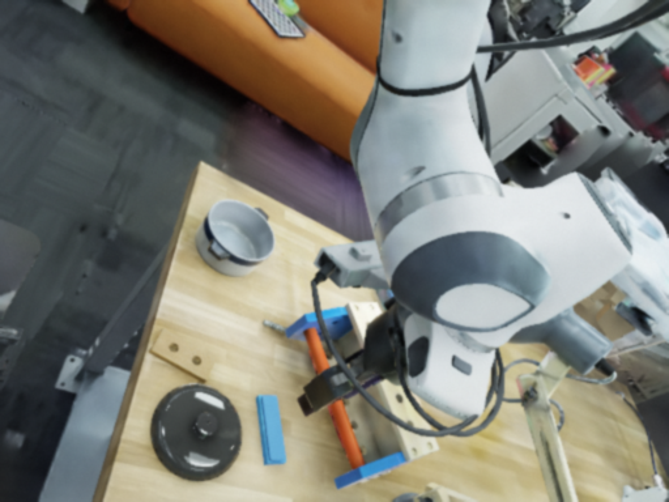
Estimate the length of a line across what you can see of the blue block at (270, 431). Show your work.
True size ≈ 9.5 cm
Opposite edges: (266, 394), (275, 463)
Size in pixels = √((275 - 266)² + (463 - 394)²) = 70 px
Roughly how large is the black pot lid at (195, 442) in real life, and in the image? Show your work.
True size ≈ 12.1 cm
Opposite edges: (195, 383), (195, 480)
Size in pixels = 480 - 383 = 97 px
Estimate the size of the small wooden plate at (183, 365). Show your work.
True size ≈ 8.7 cm
Opposite edges: (155, 339), (210, 371)
Size in pixels = √((210 - 155)² + (371 - 339)²) = 64 px
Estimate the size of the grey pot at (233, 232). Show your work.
True size ≈ 12.9 cm
Opposite edges: (209, 211), (261, 263)
Size in pixels = √((261 - 209)² + (263 - 211)²) = 74 px
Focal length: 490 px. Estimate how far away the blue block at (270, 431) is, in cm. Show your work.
Depth = focal length · true size / size in pixels = 490 · 9.5 / 70 = 66.5 cm
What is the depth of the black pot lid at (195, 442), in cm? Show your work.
Depth = focal length · true size / size in pixels = 490 · 12.1 / 97 = 61.1 cm
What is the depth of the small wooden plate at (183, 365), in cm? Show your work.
Depth = focal length · true size / size in pixels = 490 · 8.7 / 64 = 66.6 cm
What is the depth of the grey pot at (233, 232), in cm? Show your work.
Depth = focal length · true size / size in pixels = 490 · 12.9 / 74 = 85.4 cm
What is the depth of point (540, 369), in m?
0.636
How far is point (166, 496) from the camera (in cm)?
57.6
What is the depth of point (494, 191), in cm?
31.3
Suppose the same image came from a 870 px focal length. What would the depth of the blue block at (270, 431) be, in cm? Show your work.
Depth = focal length · true size / size in pixels = 870 · 9.5 / 70 = 118.1 cm
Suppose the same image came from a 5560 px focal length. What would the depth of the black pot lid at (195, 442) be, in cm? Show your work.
Depth = focal length · true size / size in pixels = 5560 · 12.1 / 97 = 693.6 cm
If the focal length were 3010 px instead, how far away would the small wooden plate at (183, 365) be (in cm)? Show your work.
Depth = focal length · true size / size in pixels = 3010 · 8.7 / 64 = 409.2 cm
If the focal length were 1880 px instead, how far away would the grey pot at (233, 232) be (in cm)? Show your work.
Depth = focal length · true size / size in pixels = 1880 · 12.9 / 74 = 327.7 cm
